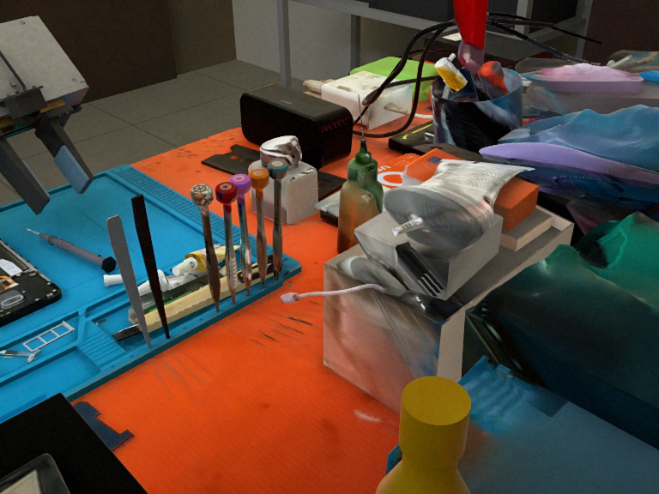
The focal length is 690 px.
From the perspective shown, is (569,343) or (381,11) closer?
(569,343)

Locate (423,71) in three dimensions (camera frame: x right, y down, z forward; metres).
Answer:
(0.136, -0.255, 0.996)

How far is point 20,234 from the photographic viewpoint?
0.67 m

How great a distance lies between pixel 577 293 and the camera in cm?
39.9

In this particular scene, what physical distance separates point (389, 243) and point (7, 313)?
0.32 metres

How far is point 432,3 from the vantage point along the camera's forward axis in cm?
210.4

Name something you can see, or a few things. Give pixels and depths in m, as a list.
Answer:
- black tweezers (143, 237): 0.469 m
- yellow bottle (440, 422): 0.248 m
- pink bag (559, 80): 0.628 m
- grey screwdriver (87, 255): 0.615 m

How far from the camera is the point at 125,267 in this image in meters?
0.47

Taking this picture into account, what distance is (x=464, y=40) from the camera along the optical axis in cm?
59.0

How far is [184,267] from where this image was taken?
560 mm

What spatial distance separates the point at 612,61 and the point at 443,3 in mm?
1495

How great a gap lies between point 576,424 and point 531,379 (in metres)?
0.04

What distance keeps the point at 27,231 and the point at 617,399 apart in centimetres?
55.2

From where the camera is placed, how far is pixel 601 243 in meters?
0.47

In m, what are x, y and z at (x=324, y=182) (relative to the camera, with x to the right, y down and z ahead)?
(-0.005, -0.071, 0.752)

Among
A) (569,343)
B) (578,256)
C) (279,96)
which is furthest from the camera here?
(279,96)

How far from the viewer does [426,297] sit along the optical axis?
1.444 ft

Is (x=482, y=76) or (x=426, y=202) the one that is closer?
(x=426, y=202)
